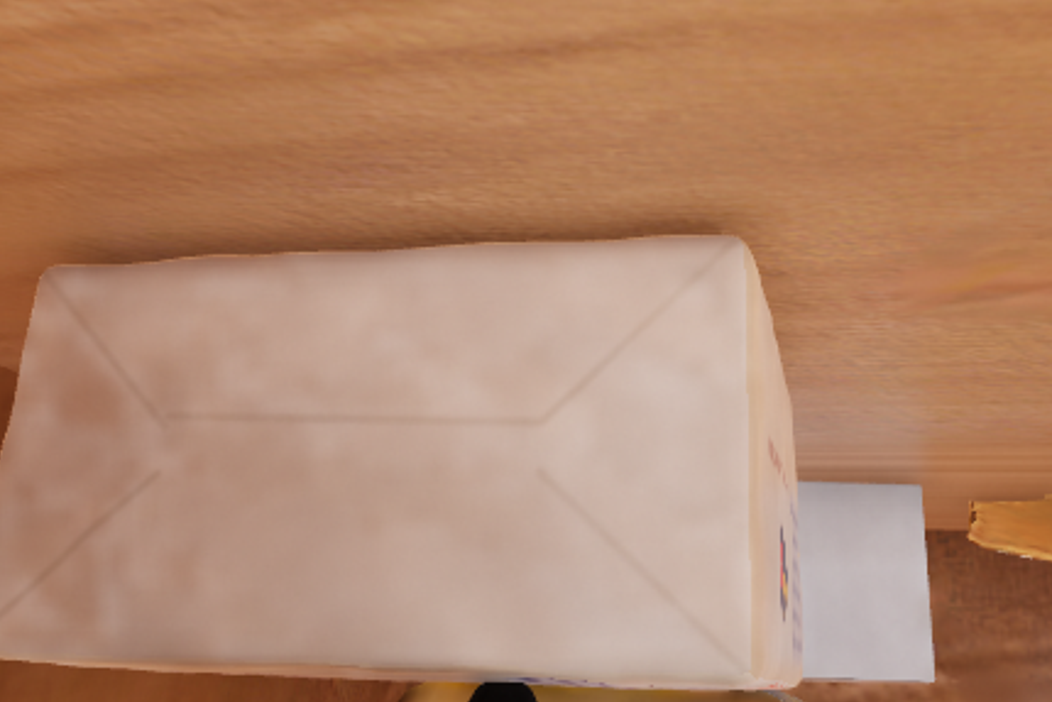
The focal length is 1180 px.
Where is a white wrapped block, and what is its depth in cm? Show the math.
Location: (395, 524)
Edge pixels: (384, 249), (384, 679)
Apparent size = 679 − 249 = 430 px
True size ≈ 3.7 cm
Distance from the camera = focal length × true size / apparent size = 1180 × 3.7 / 430 = 10.2 cm
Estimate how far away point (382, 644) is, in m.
0.095
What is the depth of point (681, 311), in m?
0.100
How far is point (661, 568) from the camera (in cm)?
9.2
